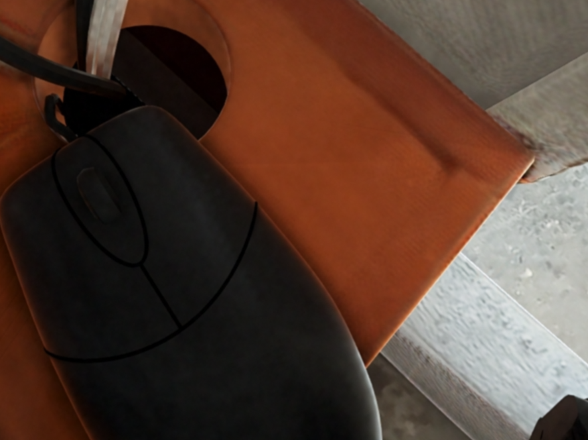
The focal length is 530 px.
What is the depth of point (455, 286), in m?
0.536
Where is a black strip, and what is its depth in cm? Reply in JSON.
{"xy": [51, 102], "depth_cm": 13.8}
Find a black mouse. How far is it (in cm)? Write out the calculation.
Pixel: (125, 214)
Endpoints: (65, 391), (310, 267)
Apparent size = √((310 - 65)² + (391 - 267)²) = 275 px
Actual size ≈ 5.5 cm
Depth = focal length · actual size / apparent size = 530 · 5.5 / 275 = 10.6 cm
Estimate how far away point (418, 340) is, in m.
0.529
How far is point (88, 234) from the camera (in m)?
0.108
